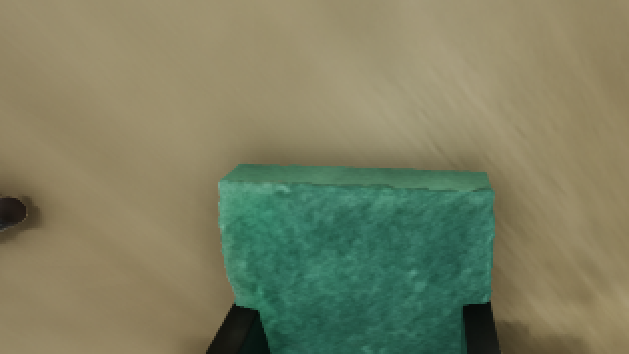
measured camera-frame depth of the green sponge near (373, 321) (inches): 3.9
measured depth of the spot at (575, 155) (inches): 3.3
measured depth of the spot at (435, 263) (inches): 3.5
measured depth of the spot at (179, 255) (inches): 4.8
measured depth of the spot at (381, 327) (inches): 3.9
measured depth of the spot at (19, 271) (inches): 5.4
